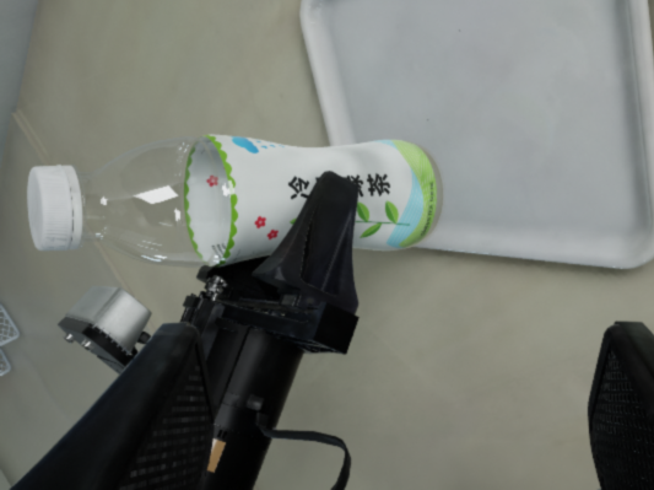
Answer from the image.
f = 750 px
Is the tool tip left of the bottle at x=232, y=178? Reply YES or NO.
NO.
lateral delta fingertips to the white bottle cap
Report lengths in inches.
left: 6.2
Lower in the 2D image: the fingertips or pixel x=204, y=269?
The fingertips.
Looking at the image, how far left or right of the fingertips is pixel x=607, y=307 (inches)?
right: 5.3
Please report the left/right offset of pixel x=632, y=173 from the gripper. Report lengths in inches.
right: 5.2
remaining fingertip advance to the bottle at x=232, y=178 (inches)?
9.3
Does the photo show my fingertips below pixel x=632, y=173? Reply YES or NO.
YES.
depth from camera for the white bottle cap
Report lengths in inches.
13.4
